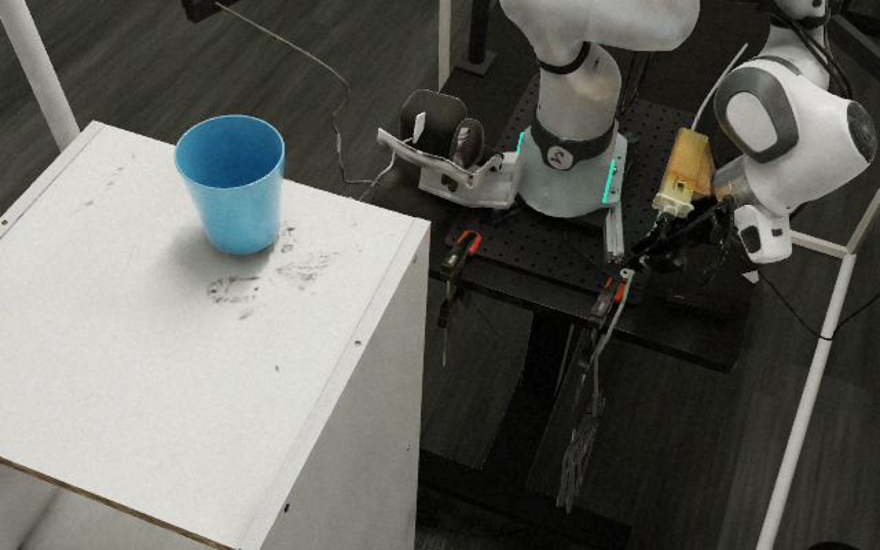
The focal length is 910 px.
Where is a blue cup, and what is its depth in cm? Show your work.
Location: (241, 167)
Edges: (228, 115), (228, 252)
Size in the image = 252 − 115 = 137 px
True size ≈ 10.2 cm
Depth = focal length × true size / size in the image = 910 × 10.2 / 137 = 67.8 cm
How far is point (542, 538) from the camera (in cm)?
203.7
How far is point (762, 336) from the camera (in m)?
2.429
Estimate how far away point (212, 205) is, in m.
0.641
